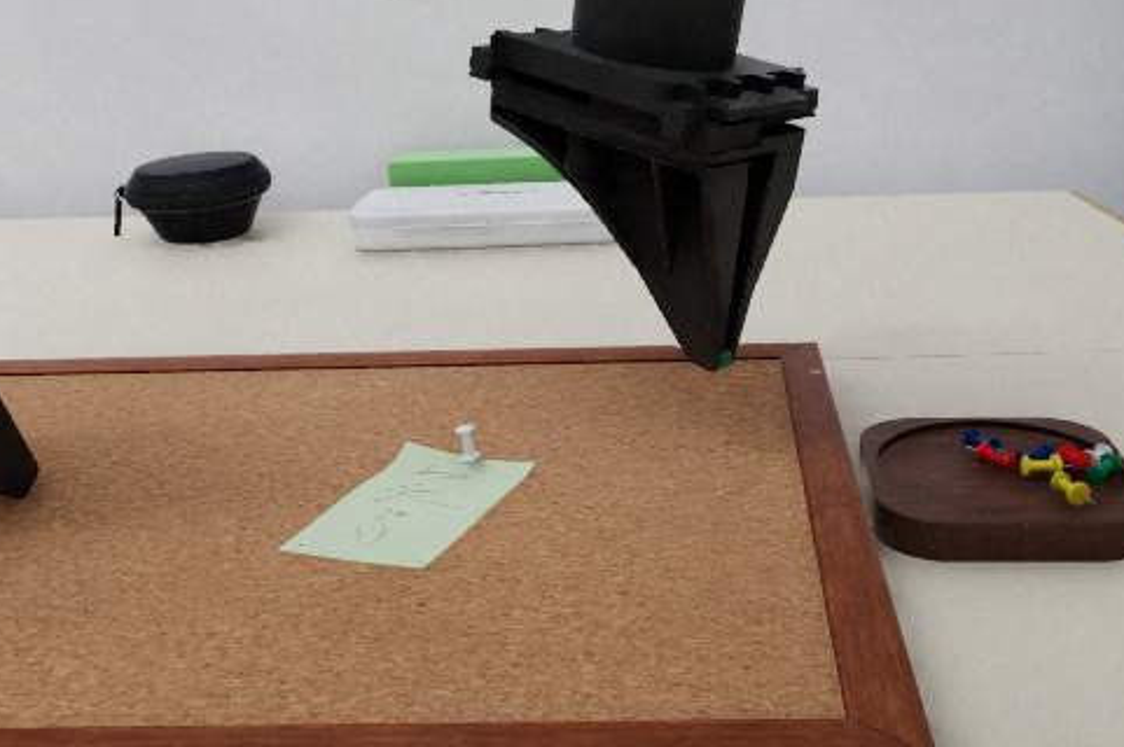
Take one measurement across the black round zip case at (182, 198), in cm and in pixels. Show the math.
Physical size ~ 10.2 cm
Edge pixels: (115, 198), (261, 198)
Size in pixels = 261 - 115 = 146 px
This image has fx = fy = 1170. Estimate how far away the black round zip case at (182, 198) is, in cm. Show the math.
Depth = focal length * physical size / size in pixels = 1170 * 10.2 / 146 = 81.7 cm
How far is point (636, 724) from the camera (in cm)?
26.9
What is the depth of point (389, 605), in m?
0.327
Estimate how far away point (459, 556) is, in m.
0.354
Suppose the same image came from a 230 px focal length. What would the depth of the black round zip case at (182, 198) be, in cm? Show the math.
Depth = focal length * physical size / size in pixels = 230 * 10.2 / 146 = 16.1 cm
